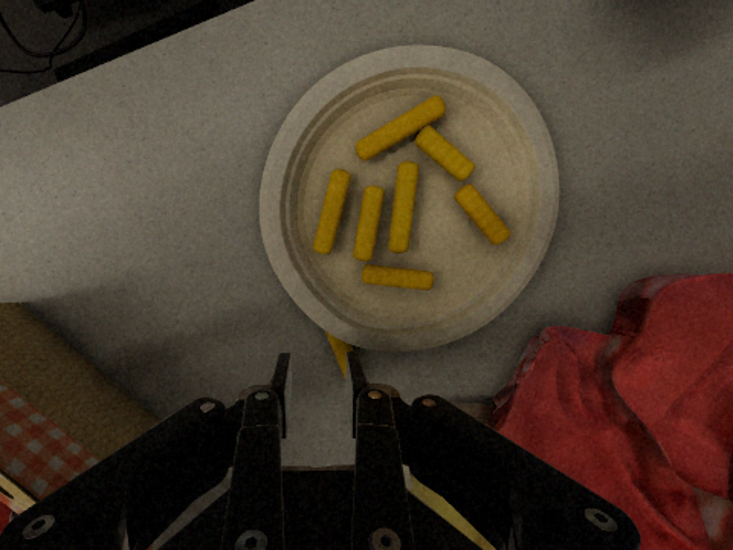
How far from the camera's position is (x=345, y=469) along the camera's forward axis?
86 millimetres

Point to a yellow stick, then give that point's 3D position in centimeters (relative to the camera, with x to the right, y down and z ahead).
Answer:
(379, 145), at (0.4, -7.4, 18.7)

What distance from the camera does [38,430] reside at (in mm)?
134

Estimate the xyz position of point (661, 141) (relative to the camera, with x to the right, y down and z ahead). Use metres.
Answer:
(0.175, -0.082, 0.226)

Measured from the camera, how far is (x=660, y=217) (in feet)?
0.778

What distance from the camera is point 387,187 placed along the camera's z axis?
0.662ft

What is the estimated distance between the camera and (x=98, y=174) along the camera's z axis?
0.568ft

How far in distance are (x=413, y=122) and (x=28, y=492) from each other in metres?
0.229

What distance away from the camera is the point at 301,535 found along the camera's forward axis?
0.214ft

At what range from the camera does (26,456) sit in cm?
12.3

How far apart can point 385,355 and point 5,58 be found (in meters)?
1.427

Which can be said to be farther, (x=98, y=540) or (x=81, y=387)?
(x=81, y=387)

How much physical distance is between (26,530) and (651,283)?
307 mm

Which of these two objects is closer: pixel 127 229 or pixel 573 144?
pixel 127 229

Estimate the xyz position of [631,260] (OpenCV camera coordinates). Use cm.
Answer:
(16.9, -0.9, 24.0)

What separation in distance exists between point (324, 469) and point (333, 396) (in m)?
0.148

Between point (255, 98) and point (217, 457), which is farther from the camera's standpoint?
point (255, 98)

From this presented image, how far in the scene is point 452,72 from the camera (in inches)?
7.29
